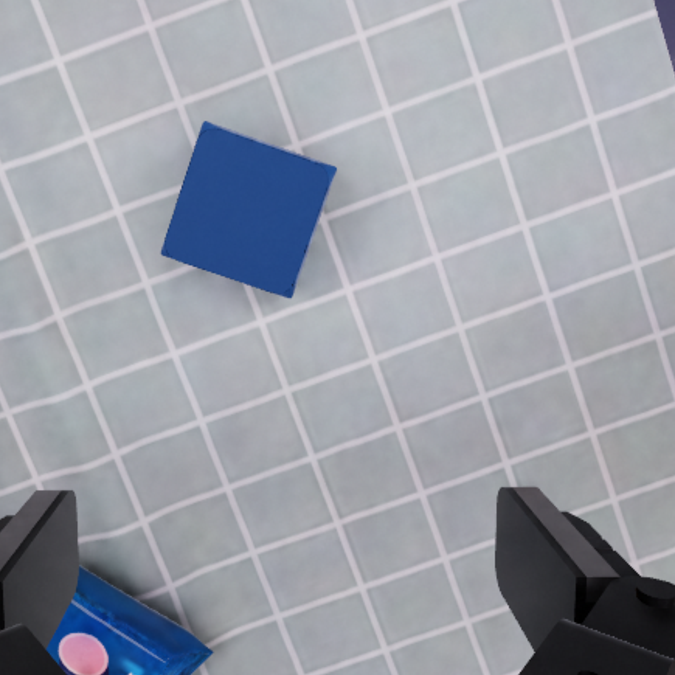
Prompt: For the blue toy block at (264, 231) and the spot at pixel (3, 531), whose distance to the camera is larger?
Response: The blue toy block at (264, 231) lies farther out.

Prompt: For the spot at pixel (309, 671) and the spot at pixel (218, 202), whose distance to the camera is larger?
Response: The spot at pixel (309, 671) lies farther out.

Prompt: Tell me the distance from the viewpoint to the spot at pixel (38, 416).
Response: It's 0.346 m away.

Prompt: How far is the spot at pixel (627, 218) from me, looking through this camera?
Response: Looks like 0.356 m.

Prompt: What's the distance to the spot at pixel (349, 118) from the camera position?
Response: Its depth is about 0.334 m.

